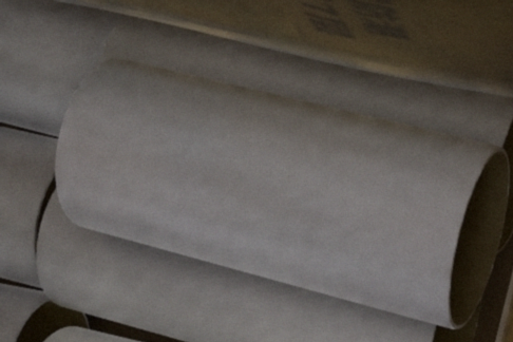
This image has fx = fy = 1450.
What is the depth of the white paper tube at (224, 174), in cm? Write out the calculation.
Actual span ≈ 10.9 cm
Endpoints: (59, 133), (499, 243)
Span in pixels = sqrt((499 - 59)^2 + (243 - 133)^2) = 454 px
Distance = focal length * actual span / span in pixels = 1450 * 10.9 / 454 = 34.8 cm
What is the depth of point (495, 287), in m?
0.39
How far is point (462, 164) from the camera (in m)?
0.32
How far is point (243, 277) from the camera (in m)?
0.36
